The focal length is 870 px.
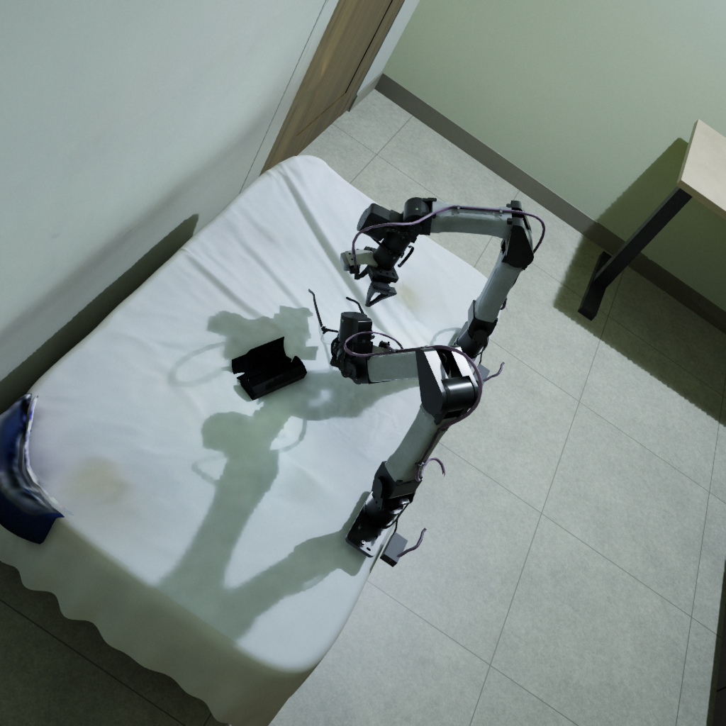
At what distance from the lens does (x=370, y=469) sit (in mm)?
1968

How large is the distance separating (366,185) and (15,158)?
2.245 m

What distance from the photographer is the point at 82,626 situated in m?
2.001

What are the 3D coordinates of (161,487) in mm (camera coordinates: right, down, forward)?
(-397, 245, 1711)

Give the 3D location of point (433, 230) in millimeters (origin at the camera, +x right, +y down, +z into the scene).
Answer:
(160, -300, 1972)

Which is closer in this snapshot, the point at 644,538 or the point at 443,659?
the point at 443,659

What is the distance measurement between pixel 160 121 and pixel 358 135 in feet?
6.425

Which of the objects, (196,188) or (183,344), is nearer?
(183,344)

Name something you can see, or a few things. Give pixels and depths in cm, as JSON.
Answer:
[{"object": "black glasses case", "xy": [257, 367], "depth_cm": 200.4}]

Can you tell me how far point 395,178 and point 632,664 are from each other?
2.079 metres

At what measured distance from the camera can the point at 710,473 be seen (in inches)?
132.21

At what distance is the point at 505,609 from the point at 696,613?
76.5 centimetres

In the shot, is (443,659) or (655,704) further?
(655,704)

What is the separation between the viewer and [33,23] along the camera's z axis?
47.10 inches

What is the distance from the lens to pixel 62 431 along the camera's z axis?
1.687 meters

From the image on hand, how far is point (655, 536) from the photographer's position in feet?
9.877

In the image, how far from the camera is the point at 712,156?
3331mm

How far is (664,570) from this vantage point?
9.611 feet
